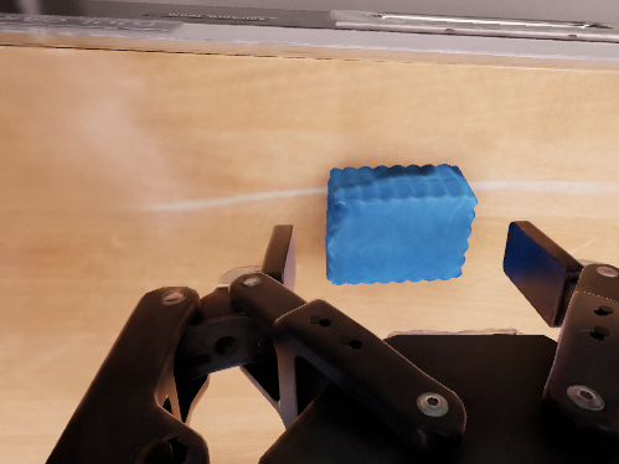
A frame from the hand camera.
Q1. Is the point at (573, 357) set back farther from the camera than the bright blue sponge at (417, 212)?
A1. No

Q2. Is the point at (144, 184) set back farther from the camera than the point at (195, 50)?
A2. Yes

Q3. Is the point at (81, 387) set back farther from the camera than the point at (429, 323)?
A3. Yes

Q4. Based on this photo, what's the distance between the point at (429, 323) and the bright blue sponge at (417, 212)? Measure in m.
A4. Approximately 0.106 m.

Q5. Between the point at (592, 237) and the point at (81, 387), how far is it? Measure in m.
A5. Approximately 0.323 m.

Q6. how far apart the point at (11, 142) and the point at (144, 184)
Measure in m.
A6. It's about 0.054 m.

